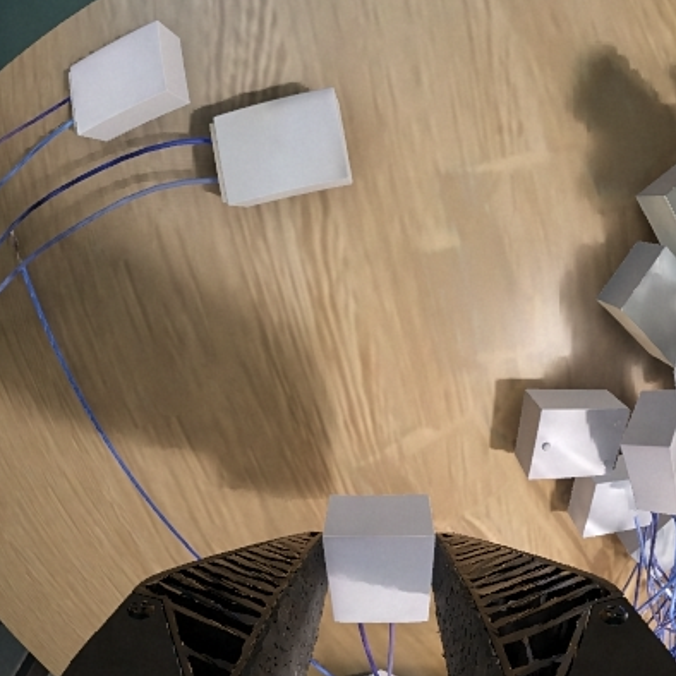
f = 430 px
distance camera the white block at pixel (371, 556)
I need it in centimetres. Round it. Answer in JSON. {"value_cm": 9}
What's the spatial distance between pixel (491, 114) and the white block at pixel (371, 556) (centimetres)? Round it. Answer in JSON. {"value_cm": 12}
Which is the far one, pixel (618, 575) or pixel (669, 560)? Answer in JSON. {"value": "pixel (618, 575)"}
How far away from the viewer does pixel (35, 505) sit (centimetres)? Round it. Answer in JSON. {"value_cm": 16}
